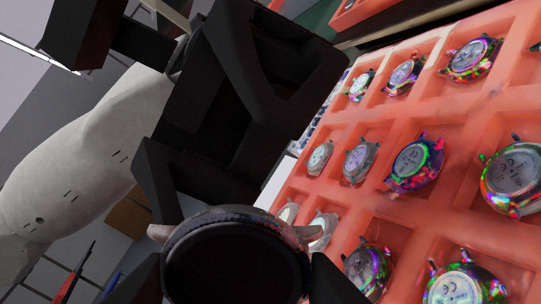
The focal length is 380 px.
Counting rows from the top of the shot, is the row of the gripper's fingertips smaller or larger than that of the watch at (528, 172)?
The row number is larger for the gripper's fingertips.
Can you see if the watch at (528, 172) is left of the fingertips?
No
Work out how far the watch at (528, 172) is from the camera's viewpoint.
Depth: 189 mm.
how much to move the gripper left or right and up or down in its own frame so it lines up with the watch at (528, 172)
Move the gripper 145 mm to the right and 17 mm down.
